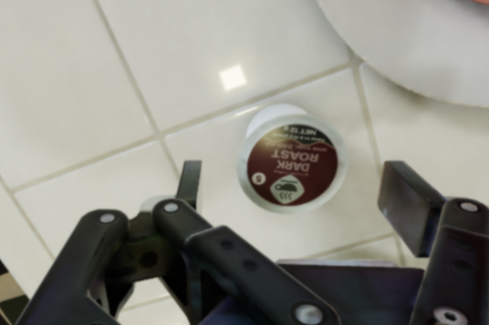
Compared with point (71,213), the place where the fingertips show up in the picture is higher.
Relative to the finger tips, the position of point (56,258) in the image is lower.
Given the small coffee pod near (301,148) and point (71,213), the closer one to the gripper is the small coffee pod near (301,148).
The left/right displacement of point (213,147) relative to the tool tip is 1.3 in to the left.
